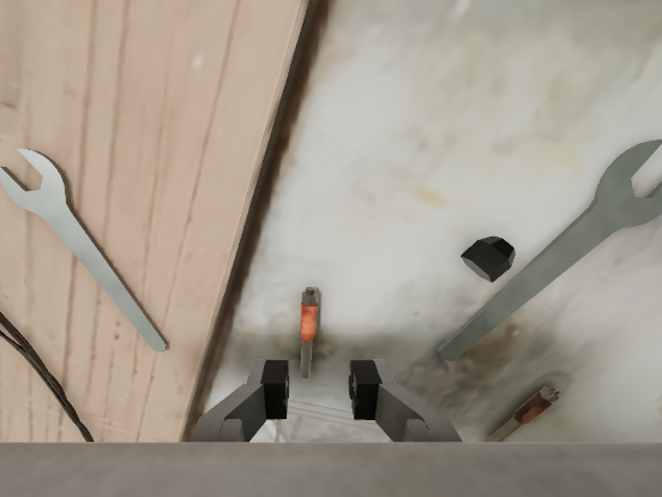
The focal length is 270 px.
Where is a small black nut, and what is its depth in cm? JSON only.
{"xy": [495, 259], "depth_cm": 12.5}
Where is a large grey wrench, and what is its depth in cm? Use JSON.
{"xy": [612, 193], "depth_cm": 13.0}
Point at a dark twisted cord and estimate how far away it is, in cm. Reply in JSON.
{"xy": [88, 436], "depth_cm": 15.6}
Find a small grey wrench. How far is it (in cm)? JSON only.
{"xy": [89, 252], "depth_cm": 12.0}
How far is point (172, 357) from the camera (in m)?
0.144
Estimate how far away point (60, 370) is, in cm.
14.6
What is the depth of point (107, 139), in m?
0.107
